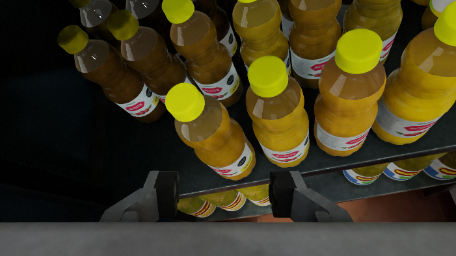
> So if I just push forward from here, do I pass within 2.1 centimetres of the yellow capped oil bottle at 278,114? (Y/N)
N.
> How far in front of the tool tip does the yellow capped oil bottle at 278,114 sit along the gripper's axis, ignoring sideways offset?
The yellow capped oil bottle at 278,114 lies ahead of the gripper tips, along the gripper axis, by 10.0 centimetres.
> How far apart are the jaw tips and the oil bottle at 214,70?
The straight-line distance between the gripper tips and the oil bottle at 214,70 is 23.1 centimetres.
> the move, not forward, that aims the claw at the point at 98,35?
The alignment correction needed for the point at 98,35 in the gripper's frame is 17.3 centimetres left and 4.6 centimetres up.
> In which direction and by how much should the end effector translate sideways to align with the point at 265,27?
To line the gripper up with the point at 265,27, it needs to move 4.7 centimetres right.
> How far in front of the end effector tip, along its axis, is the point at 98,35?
Counting only the direction the gripper points, the point at 98,35 is ahead of the jaw tips by 28.4 centimetres.
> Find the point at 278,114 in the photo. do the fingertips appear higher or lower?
In the photo, the fingertips appear lower than the point at 278,114.
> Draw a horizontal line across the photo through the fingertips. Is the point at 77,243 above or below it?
In the photo, the point at 77,243 is below the fingertips.
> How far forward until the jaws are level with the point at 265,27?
Depth-wise, along the approach, the point at 265,27 lies in front of the fingers by 18.7 centimetres.
